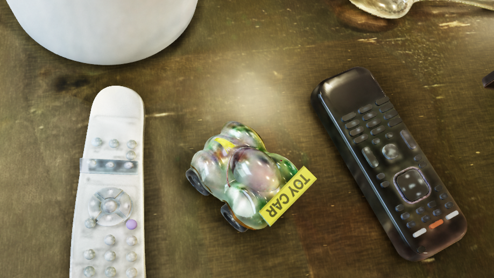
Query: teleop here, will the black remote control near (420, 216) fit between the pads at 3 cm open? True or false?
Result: False.
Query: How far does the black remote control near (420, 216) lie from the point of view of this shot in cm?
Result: 36.2
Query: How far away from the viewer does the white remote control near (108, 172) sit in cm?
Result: 33.3
